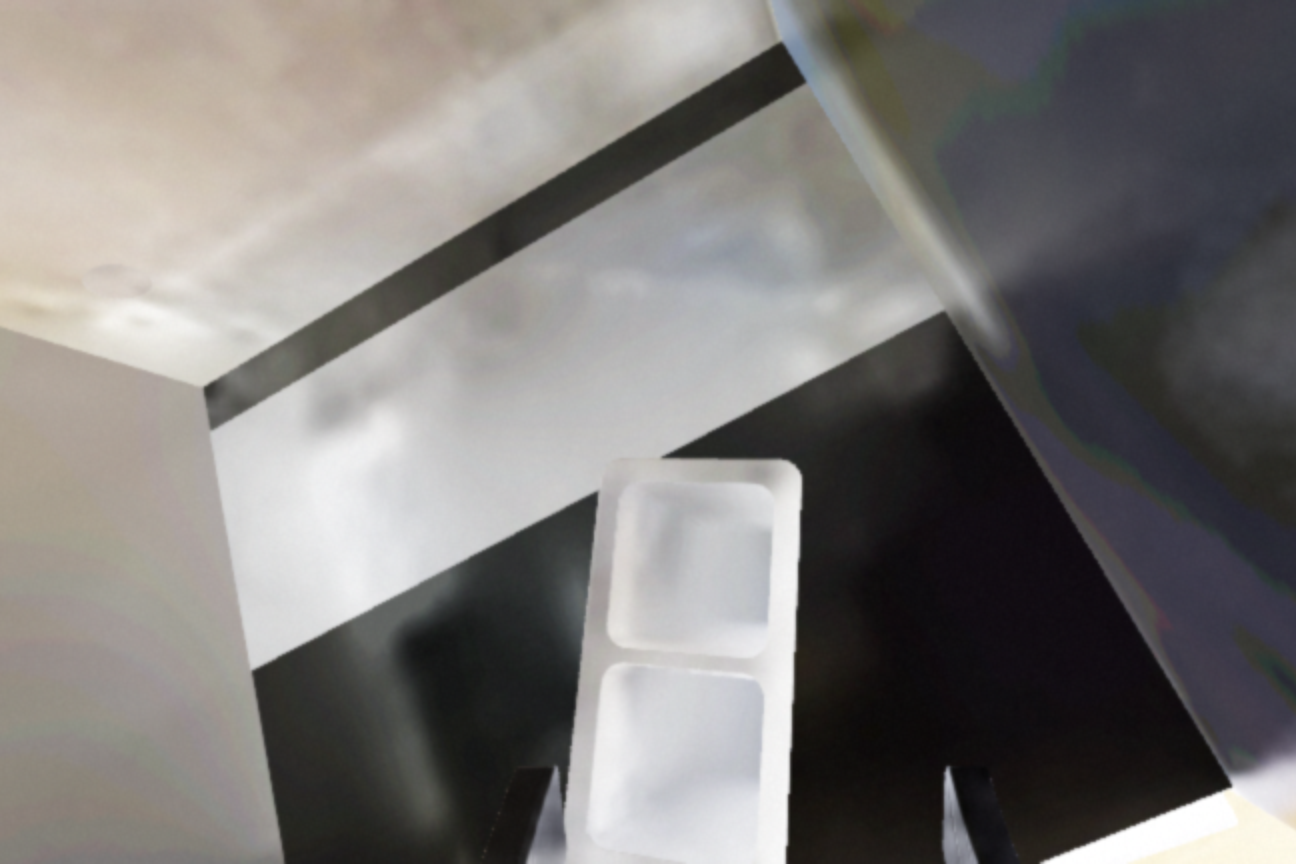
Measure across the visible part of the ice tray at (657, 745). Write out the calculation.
Physical size ≈ 5.1 cm
Opposite edges: (582, 658), (793, 666)
Size in the image = √((793 - 582)² + (666 - 658)²) = 211 px
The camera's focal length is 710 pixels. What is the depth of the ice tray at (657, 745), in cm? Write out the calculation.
Depth = focal length × physical size / size in the image = 710 × 5.1 / 211 = 17.2 cm
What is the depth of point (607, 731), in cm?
16.7
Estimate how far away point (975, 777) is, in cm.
11.8
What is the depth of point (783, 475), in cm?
16.6
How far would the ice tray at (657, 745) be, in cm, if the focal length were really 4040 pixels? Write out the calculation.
Depth = focal length × physical size / size in the image = 4040 × 5.1 / 211 = 97.6 cm
